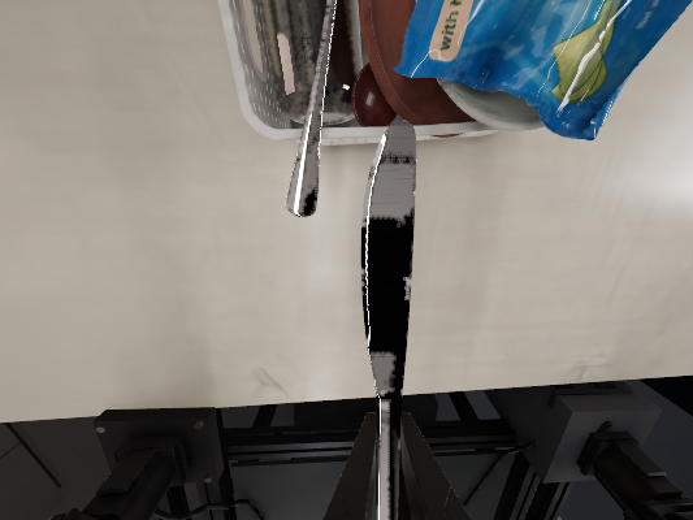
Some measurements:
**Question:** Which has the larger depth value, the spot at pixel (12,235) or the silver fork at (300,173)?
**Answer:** The spot at pixel (12,235) is further.

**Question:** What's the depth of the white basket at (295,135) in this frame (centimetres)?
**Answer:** That's 14.9 centimetres.

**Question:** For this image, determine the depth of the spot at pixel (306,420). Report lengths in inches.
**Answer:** Roughly 25.1 inches.

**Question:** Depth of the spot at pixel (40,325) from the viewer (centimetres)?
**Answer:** Maybe 29.8 centimetres.

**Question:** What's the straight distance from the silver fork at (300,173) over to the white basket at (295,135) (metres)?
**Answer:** Somewhere around 0.022 metres.

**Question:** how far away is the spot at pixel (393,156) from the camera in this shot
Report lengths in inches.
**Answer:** Roughly 2.9 inches from the viewpoint.

